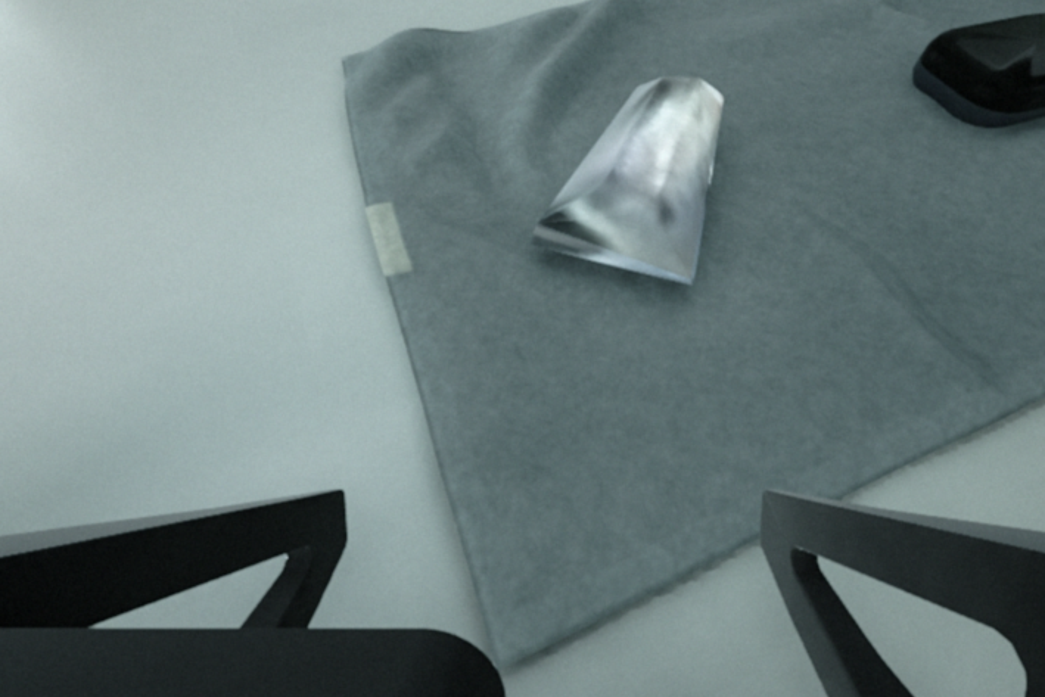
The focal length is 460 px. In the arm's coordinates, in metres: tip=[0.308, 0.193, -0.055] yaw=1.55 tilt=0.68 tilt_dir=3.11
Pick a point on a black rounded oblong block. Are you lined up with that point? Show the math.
Black rounded oblong block: pixel (979, 89)
Where the gripper would land, going straight down: (555, 538)
Error right in the picture ~ 0.218 m
Error up in the picture ~ 0.208 m
Picture right, in the arm's axes = (cos(yaw), sin(yaw)) = (cos(1.55), sin(1.55)) = (0.021, 1.000)
Picture up, in the arm's axes = (-sin(yaw), cos(yaw)) = (-1.000, 0.021)
Move = error right * picture right + error up * picture up = 0.218 * (0.021, 1.000) + 0.208 * (-1.000, 0.021) = (-0.203, 0.222) m
New position = tip + move = (0.308, 0.193) + (-0.203, 0.222) = (0.105, 0.415) m
Length of the move = sqrt((-0.203)**2 + 0.222**2) = 0.301 m
Lined up (within 0.02 m)? 0.301 >= 0.02, so no
